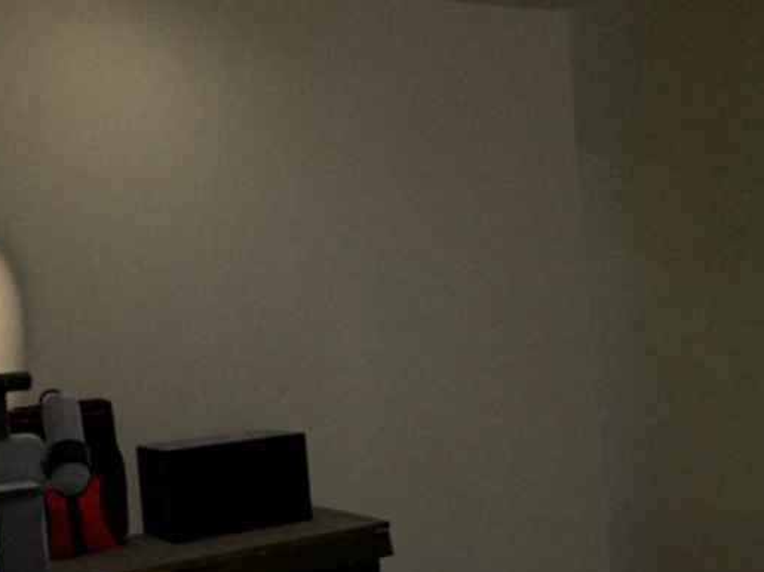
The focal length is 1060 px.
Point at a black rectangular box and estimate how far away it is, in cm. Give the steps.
Pixel: (236, 500)
Edge pixels: (140, 496), (308, 475)
Span in pixels = sqrt((308 - 140)^2 + (496 - 475)^2) = 169 px
Actual span: about 54.3 cm
Depth = focal length * actual span / span in pixels = 1060 * 54.3 / 169 = 340.6 cm
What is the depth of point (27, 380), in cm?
237.6
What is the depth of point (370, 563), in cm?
338.6
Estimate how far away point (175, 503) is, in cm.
323.2
